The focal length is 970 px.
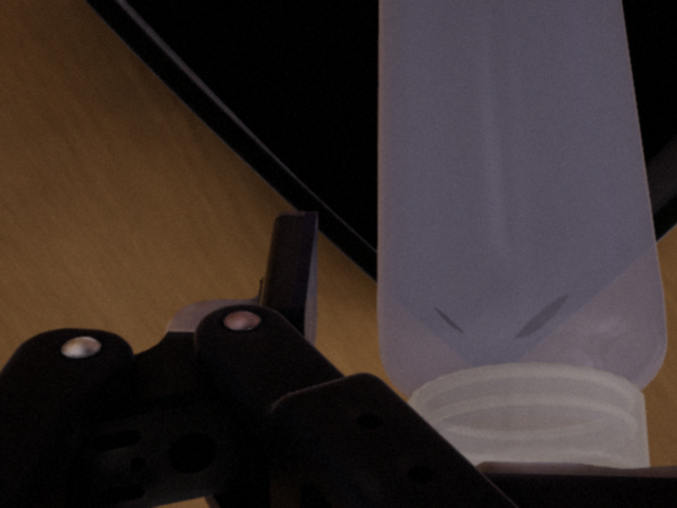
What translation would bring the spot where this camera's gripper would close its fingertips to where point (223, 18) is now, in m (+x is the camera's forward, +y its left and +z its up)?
(0.090, 0.062, 0.063)

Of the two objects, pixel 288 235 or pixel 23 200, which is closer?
pixel 288 235

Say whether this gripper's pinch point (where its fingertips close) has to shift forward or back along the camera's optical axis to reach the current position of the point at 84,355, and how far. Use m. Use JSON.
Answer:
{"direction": "back", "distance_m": 0.059}

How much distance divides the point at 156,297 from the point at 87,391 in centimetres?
16.4

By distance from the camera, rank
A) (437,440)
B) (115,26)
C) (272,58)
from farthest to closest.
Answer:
(272,58)
(115,26)
(437,440)

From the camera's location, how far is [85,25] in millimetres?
265

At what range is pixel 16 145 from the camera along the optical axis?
0.875ft

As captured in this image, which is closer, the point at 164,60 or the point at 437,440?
the point at 437,440

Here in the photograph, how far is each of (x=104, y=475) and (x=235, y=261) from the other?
155 mm

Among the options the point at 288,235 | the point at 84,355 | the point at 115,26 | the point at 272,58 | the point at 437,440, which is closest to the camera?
the point at 437,440

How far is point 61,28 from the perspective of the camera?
265mm

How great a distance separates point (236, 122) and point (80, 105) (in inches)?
3.27

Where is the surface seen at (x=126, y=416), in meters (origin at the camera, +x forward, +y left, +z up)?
(0.113, 0.025, -0.019)

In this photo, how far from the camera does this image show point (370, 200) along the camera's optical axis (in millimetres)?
263

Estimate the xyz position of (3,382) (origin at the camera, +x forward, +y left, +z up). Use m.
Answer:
(0.107, 0.037, -0.014)

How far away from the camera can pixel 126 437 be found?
114mm

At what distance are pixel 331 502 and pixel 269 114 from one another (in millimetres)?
183

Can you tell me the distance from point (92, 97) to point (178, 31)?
30 millimetres

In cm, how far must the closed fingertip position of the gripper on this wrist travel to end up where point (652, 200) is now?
6.2

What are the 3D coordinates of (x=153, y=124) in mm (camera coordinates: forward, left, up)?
(266, 51, 36)

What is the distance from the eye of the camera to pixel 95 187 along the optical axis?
267mm

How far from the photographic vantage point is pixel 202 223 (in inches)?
10.53

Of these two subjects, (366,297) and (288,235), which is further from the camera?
(366,297)

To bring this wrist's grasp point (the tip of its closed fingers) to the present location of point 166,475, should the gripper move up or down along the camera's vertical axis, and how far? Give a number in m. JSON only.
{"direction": "down", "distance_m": 0.028}

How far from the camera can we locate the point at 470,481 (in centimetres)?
8.6

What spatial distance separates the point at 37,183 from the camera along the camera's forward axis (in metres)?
0.27
